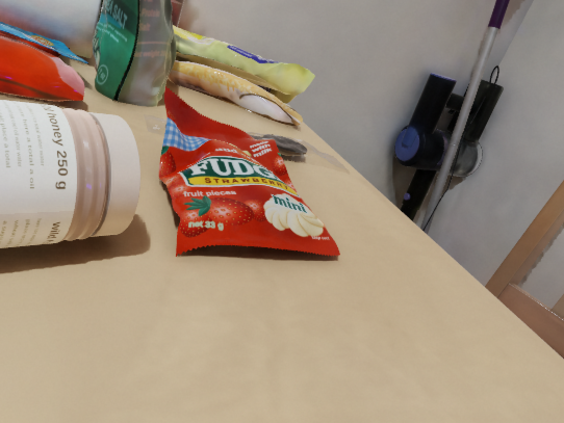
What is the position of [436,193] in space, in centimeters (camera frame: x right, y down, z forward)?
(36.9, -4.3, 104.4)

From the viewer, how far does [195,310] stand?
0.626 feet

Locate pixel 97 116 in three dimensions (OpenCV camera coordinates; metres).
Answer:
(-0.078, -0.040, 0.189)

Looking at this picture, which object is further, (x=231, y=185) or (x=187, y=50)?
(x=187, y=50)

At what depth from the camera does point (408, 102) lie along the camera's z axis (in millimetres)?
1057

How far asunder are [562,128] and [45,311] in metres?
1.074

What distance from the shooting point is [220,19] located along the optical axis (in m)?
0.802

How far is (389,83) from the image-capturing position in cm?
100.9

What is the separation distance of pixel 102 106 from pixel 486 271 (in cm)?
97.6

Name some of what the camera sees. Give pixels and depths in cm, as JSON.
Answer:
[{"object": "red wrapper", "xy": [221, 163], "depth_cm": 27.6}, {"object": "wooden chair", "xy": [561, 328], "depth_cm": 79.9}, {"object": "green pouch", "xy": [130, 2], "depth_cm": 34.8}]

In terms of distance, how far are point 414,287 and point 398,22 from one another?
81.8 centimetres

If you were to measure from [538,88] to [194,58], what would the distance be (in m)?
0.846

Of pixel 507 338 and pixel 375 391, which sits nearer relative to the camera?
pixel 375 391

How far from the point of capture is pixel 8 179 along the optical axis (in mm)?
154

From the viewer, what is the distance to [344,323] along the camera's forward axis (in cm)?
21.8

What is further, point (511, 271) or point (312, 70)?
point (312, 70)

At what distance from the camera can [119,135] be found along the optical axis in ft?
0.610

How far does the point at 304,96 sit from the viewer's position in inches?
37.27
